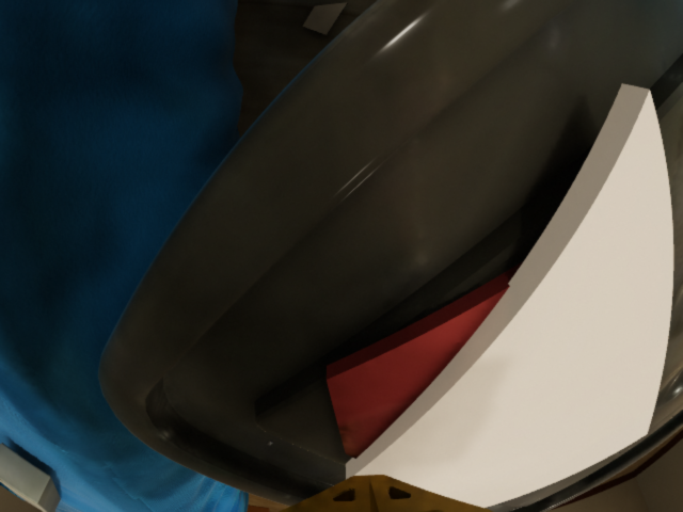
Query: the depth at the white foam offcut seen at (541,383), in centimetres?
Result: 9.5 cm
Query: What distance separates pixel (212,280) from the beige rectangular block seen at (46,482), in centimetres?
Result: 22.1 cm
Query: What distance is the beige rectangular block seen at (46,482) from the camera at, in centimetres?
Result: 11.8 cm
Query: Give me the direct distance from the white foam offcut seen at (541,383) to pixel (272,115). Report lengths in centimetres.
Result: 11.6 cm
